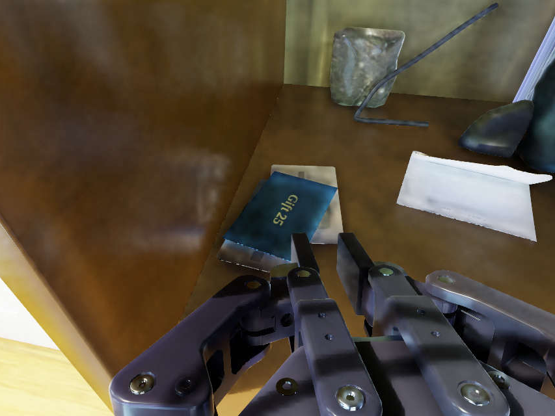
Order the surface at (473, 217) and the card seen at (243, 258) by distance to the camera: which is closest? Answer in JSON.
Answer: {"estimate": "card seen at (243, 258)"}
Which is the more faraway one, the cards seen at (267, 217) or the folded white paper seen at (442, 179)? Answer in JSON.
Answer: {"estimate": "folded white paper"}
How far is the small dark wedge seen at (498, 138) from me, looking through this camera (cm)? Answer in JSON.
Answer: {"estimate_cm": 30.4}
